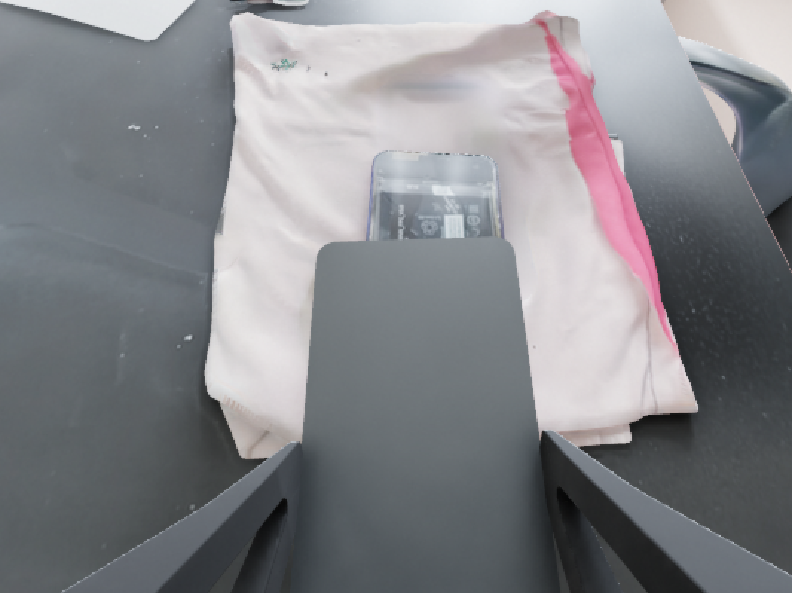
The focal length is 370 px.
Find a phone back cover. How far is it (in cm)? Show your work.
Position in the image: (439, 480)
Edge pixels: (303, 415), (536, 415)
Span in the image = 536 - 303 = 233 px
Real span ≈ 7.1 cm
Depth = focal length · real span / span in the image = 370 · 7.1 / 233 = 11.3 cm
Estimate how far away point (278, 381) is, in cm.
16.3
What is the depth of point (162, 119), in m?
0.24
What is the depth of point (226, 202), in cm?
21.1
